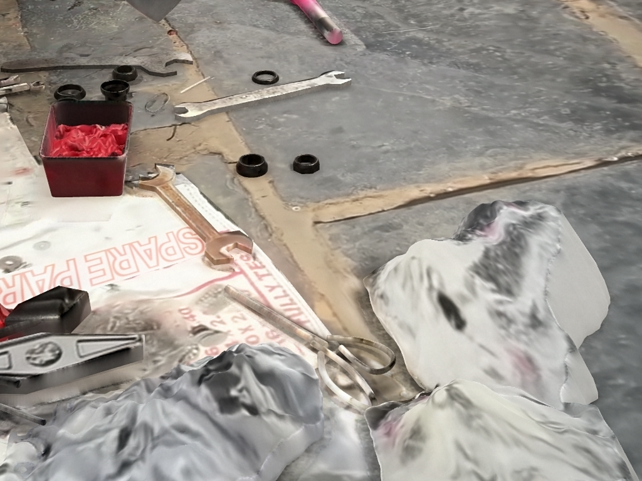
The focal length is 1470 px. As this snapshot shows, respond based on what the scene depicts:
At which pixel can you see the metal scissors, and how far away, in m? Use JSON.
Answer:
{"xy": [310, 338], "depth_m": 1.480}

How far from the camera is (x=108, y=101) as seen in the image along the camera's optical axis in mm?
1817

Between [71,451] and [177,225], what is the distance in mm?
413

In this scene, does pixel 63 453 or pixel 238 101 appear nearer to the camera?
pixel 63 453

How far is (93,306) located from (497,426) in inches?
18.70

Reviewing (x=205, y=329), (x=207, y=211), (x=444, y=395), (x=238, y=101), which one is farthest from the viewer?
(x=238, y=101)

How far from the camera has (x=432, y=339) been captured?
1.46m

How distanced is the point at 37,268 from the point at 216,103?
1.387ft

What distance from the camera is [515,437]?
127.8 centimetres

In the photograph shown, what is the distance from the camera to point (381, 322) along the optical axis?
1499mm

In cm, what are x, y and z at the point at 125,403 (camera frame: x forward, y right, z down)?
(137.5, -18.3, 15.2)

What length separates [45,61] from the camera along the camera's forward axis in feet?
6.65

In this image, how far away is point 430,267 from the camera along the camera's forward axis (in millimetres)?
1498

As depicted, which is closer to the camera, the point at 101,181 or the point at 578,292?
the point at 578,292

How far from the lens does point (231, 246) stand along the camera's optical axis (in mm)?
1627

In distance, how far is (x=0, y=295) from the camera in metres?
1.55

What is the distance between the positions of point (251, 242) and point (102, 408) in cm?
33.2

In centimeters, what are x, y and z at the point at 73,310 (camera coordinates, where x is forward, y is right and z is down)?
(149.3, -25.2, 7.1)
